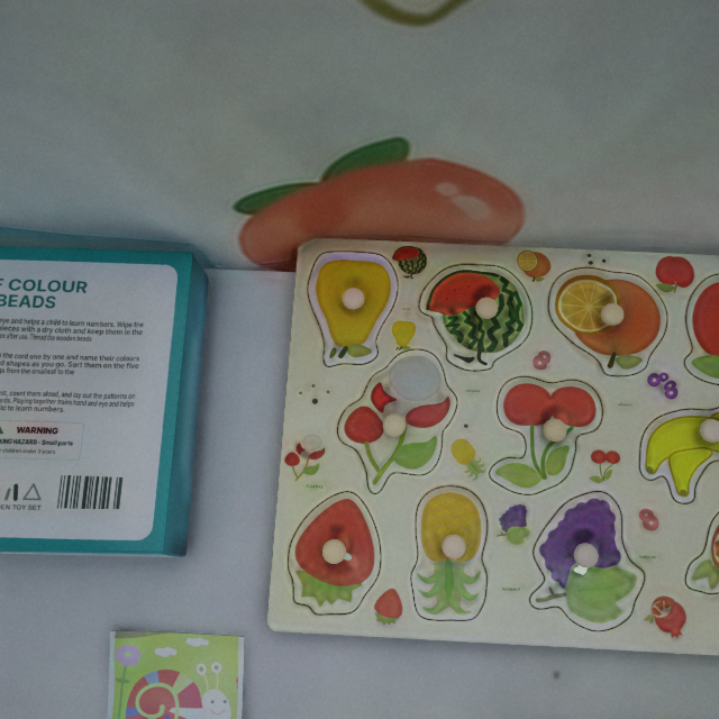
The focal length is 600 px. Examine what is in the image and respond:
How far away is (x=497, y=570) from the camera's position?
30.7 cm

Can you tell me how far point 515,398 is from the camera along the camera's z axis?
322 millimetres

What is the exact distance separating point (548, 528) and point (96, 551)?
225 millimetres

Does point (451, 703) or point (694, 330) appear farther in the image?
point (694, 330)

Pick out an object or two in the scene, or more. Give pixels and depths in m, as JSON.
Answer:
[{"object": "beige fruit puzzle board", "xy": [325, 391], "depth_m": 0.323}]

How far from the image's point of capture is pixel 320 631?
0.992 ft

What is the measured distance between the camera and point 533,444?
1.041 feet

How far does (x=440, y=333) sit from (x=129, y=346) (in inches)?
6.40

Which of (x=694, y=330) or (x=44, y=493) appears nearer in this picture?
(x=44, y=493)

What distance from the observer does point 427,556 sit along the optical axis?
1.011 feet

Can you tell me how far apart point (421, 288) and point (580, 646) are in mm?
201

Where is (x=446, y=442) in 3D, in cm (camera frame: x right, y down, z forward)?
(4.6, 4.4, 31.8)

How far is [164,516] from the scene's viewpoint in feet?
0.949

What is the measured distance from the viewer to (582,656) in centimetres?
30.6

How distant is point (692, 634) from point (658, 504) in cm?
6.4

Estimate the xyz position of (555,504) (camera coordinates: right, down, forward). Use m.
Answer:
(0.102, 0.076, 0.312)

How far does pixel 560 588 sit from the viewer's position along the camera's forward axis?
0.305 meters
